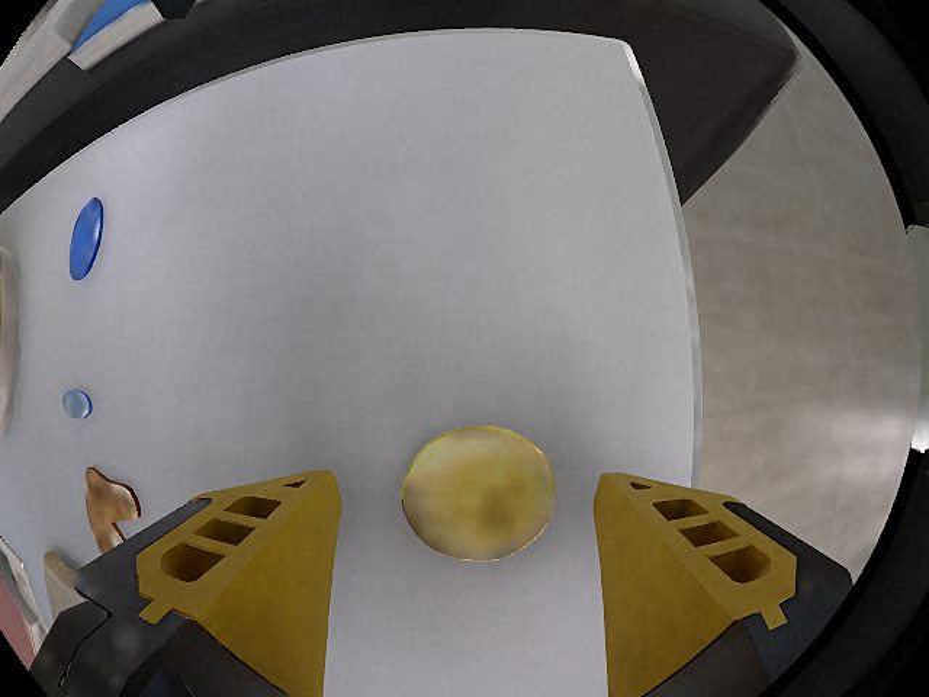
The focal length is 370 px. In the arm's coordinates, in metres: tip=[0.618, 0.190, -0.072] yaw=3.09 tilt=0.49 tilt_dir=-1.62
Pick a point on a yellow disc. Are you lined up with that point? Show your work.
Yellow disc: at (475, 474)
Where the gripper would land: (467, 476)
Error right in the picture ≈ 0.002 m
Error up in the picture ≈ 0.000 m
Picture right, in the arm's axes = (cos(yaw), sin(yaw)) = (cos(3.09), sin(3.09)) = (-0.999, 0.052)
Picture up, in the arm's axes = (-sin(yaw), cos(yaw)) = (-0.052, -0.999)
Move = error right × picture right + error up × picture up = 0.002 × (-0.999, 0.052) + 0.000 × (-0.052, -0.999) = (-0.002, 0.000) m
Target = tip + move = (0.618, 0.190) + (-0.002, 0.000) = (0.616, 0.190) m
Distance to move = √((-0.002)² + 0.000²) = 0.002 m
Lined up (within 0.02 m)? 0.002 < 0.02, so yes
